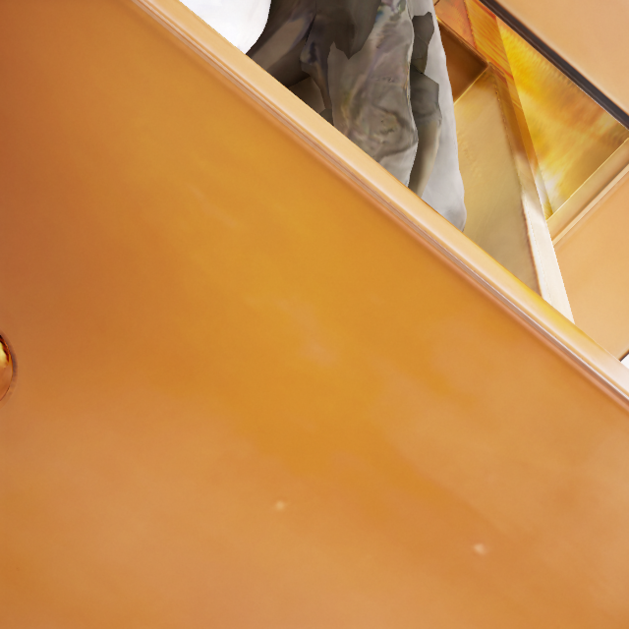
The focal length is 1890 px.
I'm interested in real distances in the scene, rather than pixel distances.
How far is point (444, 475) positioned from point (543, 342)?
0.117ft

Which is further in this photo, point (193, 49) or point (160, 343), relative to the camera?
point (160, 343)

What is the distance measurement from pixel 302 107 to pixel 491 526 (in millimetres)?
97

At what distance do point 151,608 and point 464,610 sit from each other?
67mm

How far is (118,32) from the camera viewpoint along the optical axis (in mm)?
349

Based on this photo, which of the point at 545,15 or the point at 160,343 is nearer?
the point at 160,343

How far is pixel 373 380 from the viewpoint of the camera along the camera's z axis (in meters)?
0.379

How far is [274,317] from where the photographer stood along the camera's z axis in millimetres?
373

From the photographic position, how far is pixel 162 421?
1.256 ft

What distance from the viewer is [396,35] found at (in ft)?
1.727

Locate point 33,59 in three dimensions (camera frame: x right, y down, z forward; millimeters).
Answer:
(-52, -48, 351)

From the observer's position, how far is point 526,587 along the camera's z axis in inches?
15.71

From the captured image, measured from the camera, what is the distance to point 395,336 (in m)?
0.375

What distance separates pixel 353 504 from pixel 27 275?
0.271 ft

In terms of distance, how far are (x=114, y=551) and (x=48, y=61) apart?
0.107m

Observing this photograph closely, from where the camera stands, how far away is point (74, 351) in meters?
0.376

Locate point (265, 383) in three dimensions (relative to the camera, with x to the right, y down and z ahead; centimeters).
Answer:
(-1.0, 1.4, 37.9)

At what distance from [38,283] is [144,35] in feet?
0.181

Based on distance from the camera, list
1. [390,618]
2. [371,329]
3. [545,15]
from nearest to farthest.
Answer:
[371,329] < [390,618] < [545,15]

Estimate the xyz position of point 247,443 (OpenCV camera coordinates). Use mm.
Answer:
(-14, 26, 385)

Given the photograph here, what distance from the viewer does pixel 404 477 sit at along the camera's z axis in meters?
0.388

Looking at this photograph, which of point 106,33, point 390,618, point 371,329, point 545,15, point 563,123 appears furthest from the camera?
point 563,123

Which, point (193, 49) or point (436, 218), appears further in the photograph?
point (436, 218)
